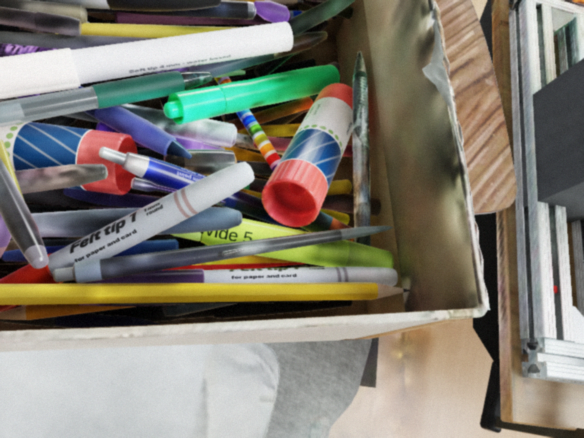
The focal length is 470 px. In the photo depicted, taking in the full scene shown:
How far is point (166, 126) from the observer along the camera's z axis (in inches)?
8.97

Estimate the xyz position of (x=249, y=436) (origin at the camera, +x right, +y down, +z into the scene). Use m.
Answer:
(-0.049, 0.255, 0.552)

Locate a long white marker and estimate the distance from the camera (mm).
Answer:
(106, 68), 206 mm

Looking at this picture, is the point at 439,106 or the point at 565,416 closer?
the point at 439,106

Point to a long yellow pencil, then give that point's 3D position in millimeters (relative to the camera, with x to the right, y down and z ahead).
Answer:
(104, 293), at (-70, 28, 176)

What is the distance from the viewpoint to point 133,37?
0.747 feet

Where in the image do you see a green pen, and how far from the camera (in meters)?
(52, 102), 0.192 meters

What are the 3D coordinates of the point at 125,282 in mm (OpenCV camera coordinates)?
(-65, 25, 185)

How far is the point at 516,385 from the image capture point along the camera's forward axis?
1.624ft

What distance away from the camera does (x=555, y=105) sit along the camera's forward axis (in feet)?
1.74

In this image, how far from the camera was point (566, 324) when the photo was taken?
0.49m

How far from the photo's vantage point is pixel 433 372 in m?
1.27

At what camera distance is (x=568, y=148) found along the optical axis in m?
0.50

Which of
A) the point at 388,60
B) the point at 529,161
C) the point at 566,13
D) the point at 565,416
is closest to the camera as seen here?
the point at 388,60

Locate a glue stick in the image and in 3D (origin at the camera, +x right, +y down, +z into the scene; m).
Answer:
(328,138), at (0.018, -0.038, 0.224)

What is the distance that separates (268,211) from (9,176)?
0.333 ft

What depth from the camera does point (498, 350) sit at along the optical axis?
0.53 metres

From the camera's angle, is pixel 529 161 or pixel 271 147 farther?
pixel 529 161

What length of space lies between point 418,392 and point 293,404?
2.099 ft

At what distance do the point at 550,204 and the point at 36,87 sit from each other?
51.7 centimetres

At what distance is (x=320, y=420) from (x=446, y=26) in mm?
604
